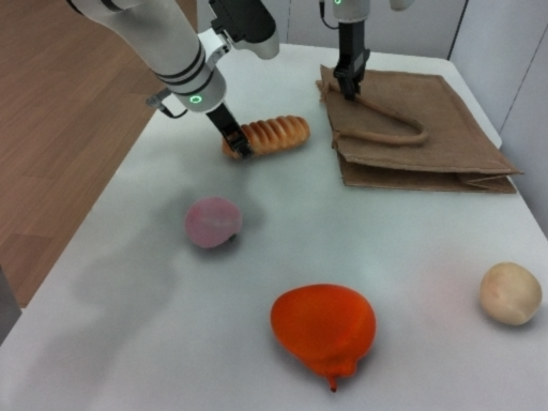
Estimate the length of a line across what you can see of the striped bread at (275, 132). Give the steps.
True span ≈ 5.1 cm
Edges: (273, 119), (280, 150)
Span in pixels = √((280 - 273)² + (150 - 119)²) = 32 px
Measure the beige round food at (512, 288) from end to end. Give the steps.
True span ≈ 6.0 cm
Edges: (497, 319), (523, 267)
Span in pixels = √((523 - 497)² + (319 - 267)²) = 58 px
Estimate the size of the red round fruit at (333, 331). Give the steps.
True span ≈ 8.6 cm
Edges: (289, 291), (362, 357)
Span in pixels = √((362 - 289)² + (357 - 291)²) = 98 px
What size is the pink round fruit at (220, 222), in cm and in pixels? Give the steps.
True span ≈ 6.4 cm
Edges: (184, 222), (241, 222)
Span in pixels = 241 - 184 = 57 px
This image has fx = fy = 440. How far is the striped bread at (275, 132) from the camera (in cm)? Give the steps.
Distance from the camera = focal length · true span / span in pixels = 440 · 5.1 / 32 = 70.1 cm
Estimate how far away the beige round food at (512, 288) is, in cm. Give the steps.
Distance from the camera = focal length · true span / span in pixels = 440 · 6.0 / 58 = 45.5 cm
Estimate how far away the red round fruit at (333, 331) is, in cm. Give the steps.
Distance from the camera = focal length · true span / span in pixels = 440 · 8.6 / 98 = 38.6 cm
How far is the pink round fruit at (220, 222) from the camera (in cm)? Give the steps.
Distance from the camera = focal length · true span / span in pixels = 440 · 6.4 / 57 = 49.4 cm
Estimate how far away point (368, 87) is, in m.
0.84
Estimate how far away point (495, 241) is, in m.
0.55
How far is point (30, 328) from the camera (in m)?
0.41
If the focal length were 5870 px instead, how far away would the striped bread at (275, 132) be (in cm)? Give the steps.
Distance from the camera = focal length · true span / span in pixels = 5870 · 5.1 / 32 = 935.5 cm
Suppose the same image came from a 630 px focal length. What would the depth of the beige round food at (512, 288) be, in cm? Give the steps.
Distance from the camera = focal length · true span / span in pixels = 630 · 6.0 / 58 = 65.2 cm
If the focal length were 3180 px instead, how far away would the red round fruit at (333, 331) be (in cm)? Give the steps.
Distance from the camera = focal length · true span / span in pixels = 3180 · 8.6 / 98 = 279.1 cm
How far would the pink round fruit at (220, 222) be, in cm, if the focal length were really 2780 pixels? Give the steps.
Distance from the camera = focal length · true span / span in pixels = 2780 · 6.4 / 57 = 312.1 cm
